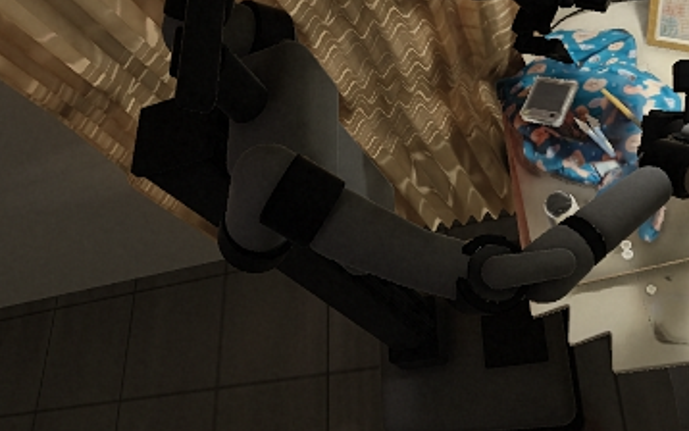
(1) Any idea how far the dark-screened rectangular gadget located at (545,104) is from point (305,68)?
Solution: About 20.7 in apart.
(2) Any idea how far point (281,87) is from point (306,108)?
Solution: About 1.7 in apart.
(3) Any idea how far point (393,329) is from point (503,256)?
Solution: About 33.1 in apart.
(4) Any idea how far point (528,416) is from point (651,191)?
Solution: About 35.9 in apart.
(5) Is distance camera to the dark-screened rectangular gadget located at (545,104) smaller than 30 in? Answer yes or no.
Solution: No
